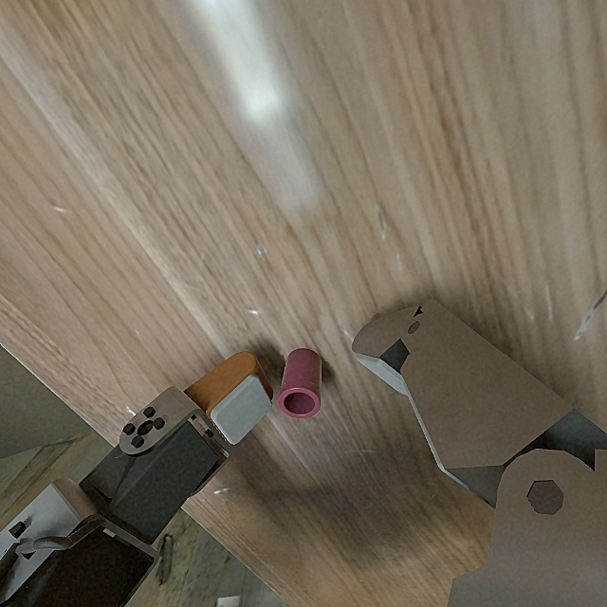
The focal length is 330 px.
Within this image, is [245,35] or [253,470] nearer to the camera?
[245,35]

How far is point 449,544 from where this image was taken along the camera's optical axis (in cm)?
24.2

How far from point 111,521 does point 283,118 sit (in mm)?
143

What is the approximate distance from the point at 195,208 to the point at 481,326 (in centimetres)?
13.3

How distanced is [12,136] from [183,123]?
0.216 ft

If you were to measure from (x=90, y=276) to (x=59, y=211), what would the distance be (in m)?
0.030

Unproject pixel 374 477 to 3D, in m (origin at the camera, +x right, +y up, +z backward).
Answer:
(0.044, -0.109, -0.209)

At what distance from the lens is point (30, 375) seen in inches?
56.44

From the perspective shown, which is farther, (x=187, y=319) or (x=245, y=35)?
(x=187, y=319)

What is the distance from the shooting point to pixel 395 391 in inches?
6.79

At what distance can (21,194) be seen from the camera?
134mm

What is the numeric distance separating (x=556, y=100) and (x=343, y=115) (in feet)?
0.221

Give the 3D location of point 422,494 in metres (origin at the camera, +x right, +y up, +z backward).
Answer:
(0.077, -0.123, -0.215)

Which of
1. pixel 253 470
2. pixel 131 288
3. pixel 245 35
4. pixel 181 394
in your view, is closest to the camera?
pixel 245 35

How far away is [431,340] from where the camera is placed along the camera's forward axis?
9.4 cm

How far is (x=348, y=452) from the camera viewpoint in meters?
0.199

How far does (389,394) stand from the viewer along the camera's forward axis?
0.174 m

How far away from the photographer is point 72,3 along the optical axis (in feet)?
0.337

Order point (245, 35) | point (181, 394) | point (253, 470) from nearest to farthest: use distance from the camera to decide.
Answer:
point (245, 35), point (181, 394), point (253, 470)

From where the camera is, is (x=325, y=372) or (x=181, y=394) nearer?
(x=181, y=394)

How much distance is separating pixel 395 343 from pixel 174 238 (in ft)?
0.322

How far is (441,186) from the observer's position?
0.398 feet

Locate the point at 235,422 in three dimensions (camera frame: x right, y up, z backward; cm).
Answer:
(-2.8, -4.8, -13.6)
